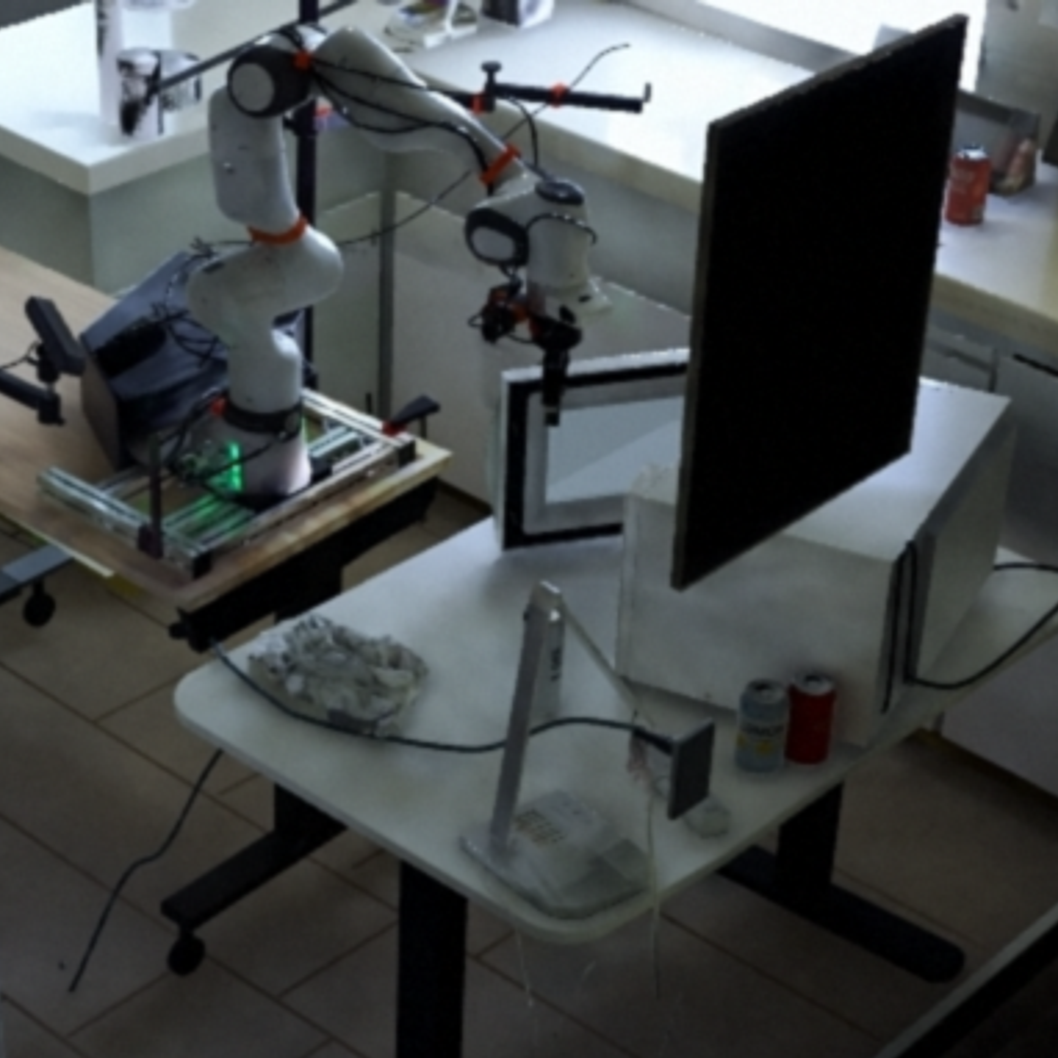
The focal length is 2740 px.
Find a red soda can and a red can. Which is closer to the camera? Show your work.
Red soda can: at (970, 181), depth ~ 462.0 cm
Red can: at (804, 704), depth ~ 364.7 cm
Depths: 364.7 < 462.0
Answer: red can
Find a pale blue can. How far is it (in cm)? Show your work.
Pixel: (768, 738)
Endpoints: (756, 774), (768, 678)
Apparent size = sqrt((768 - 756)**2 + (774 - 678)**2) = 97 px
Real size ~ 13.1 cm
Distance from the camera = focal length * real size / apparent size = 2740 * 13.1 / 97 = 370.0 cm
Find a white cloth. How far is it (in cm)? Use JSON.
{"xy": [344, 657], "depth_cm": 381.0}
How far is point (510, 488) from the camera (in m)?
4.095
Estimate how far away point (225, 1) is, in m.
5.610
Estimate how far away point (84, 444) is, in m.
4.450
